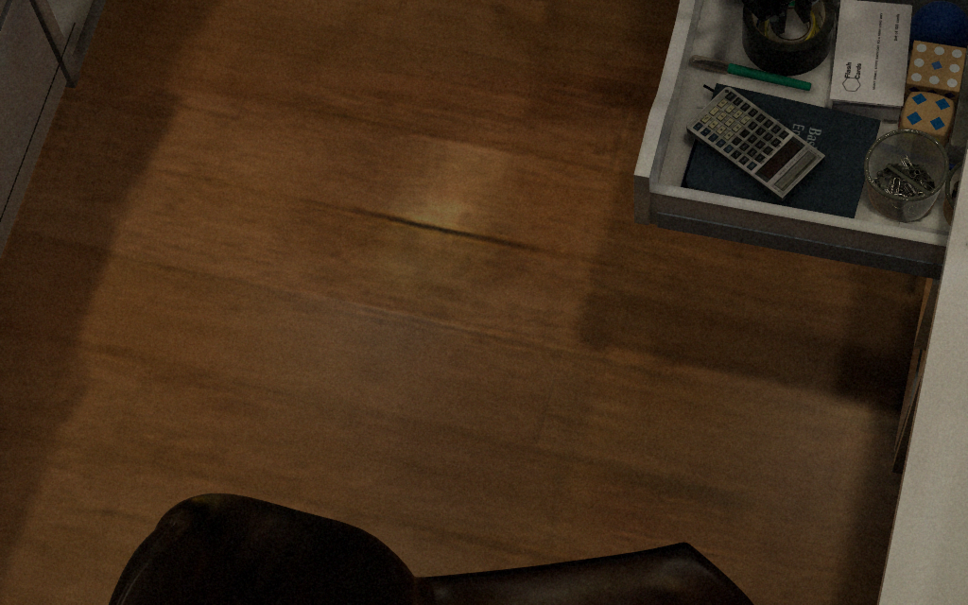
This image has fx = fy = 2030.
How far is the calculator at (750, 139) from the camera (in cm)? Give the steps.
Real size: about 13.4 cm
Edge pixels: (705, 106), (804, 179)
Size in the image = sqrt((804 - 705)^2 + (179 - 106)^2) = 123 px
Depth = focal length * real size / size in the image = 2030 * 13.4 / 123 = 221.2 cm
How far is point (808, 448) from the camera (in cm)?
254.6
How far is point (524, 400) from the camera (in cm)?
260.1
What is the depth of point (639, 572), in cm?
195.7
